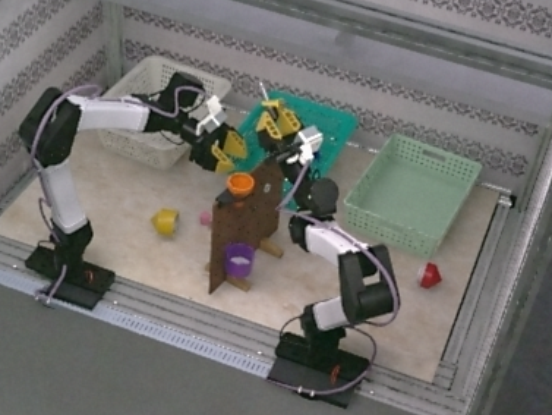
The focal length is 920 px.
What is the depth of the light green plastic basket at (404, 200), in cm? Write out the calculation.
Real size ≈ 26.4 cm
Edges: (361, 175), (458, 213)
Size in pixels = √((458 - 361)² + (213 - 175)²) = 104 px
Distance = focal length × real size / size in pixels = 920 × 26.4 / 104 = 233.5 cm
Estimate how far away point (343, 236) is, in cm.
169.9
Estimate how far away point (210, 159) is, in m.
1.96
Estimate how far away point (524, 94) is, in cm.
111.4
